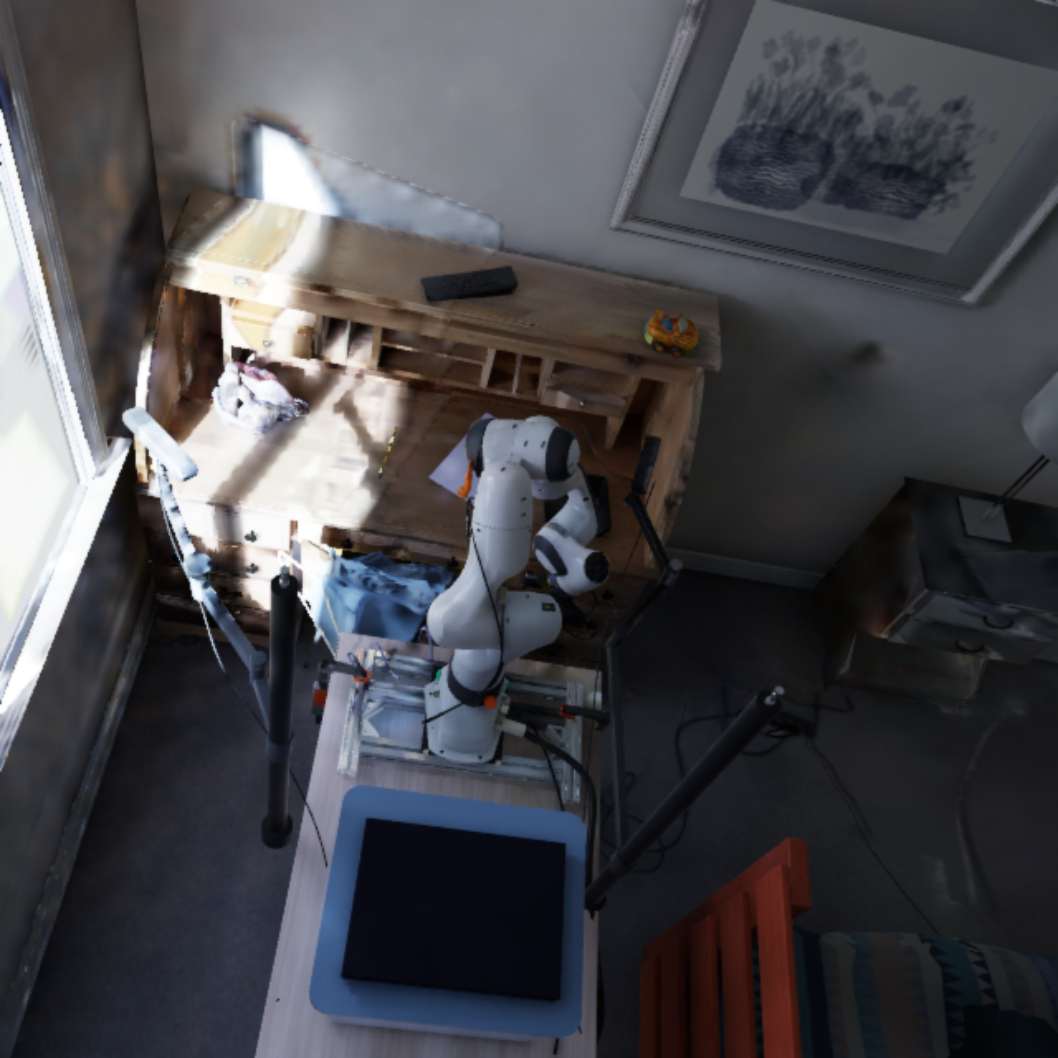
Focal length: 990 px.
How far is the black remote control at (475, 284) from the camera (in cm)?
230.3
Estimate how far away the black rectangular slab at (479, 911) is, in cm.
168.8
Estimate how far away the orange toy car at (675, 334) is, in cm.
225.0
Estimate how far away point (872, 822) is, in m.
3.038
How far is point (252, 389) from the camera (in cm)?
239.3
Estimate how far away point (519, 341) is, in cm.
227.6
